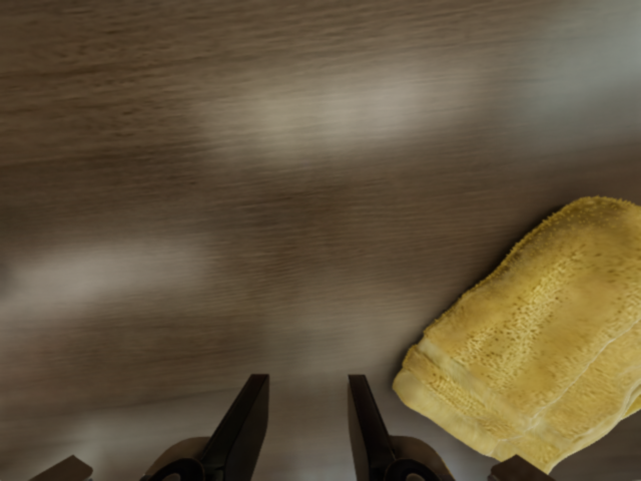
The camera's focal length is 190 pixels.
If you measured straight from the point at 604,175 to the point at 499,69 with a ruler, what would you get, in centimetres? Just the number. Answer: 9.8
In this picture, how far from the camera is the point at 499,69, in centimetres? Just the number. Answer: 10.9
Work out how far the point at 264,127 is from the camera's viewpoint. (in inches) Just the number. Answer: 4.6
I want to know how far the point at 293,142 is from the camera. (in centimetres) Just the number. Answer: 11.8
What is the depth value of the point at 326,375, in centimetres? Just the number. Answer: 15.6
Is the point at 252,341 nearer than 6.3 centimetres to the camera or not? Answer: no
